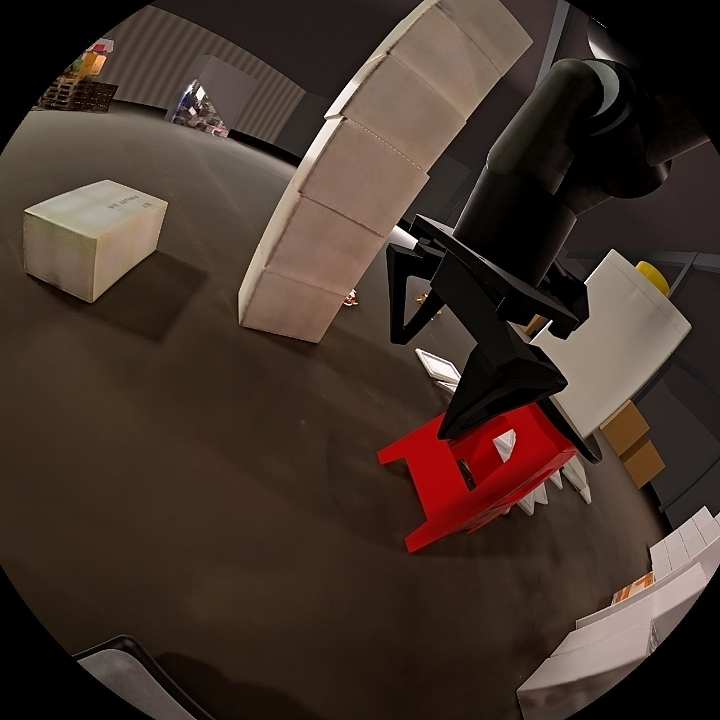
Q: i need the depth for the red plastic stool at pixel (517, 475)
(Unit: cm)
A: 52.0 centimeters
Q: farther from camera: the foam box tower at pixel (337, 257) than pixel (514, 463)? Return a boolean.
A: True
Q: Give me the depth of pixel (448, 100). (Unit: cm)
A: 58.6 centimeters
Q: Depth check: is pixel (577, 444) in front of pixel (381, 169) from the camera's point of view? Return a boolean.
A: True
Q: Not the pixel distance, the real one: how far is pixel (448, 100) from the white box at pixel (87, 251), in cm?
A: 115.2 centimeters
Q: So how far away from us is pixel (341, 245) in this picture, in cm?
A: 87.5 centimeters
